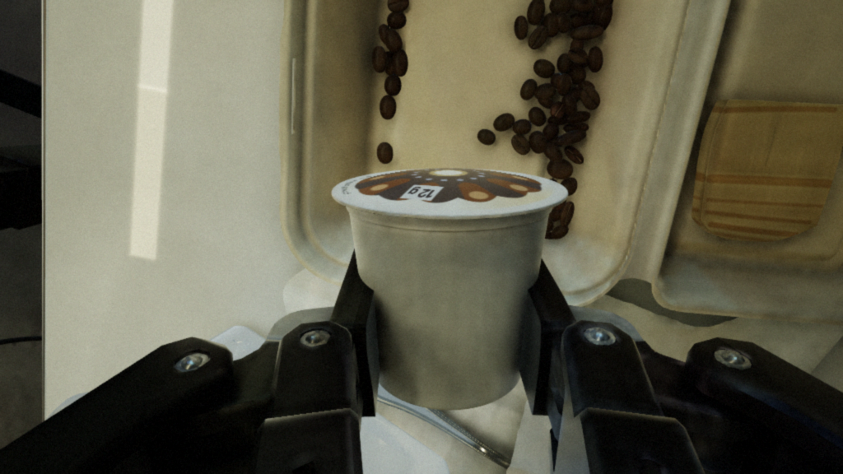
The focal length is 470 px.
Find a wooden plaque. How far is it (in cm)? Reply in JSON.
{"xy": [771, 160], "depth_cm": 22.1}
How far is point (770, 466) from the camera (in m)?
0.073
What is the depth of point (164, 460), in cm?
7.8
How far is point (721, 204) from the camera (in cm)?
22.5
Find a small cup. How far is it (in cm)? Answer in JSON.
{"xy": [437, 350], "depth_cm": 9.3}
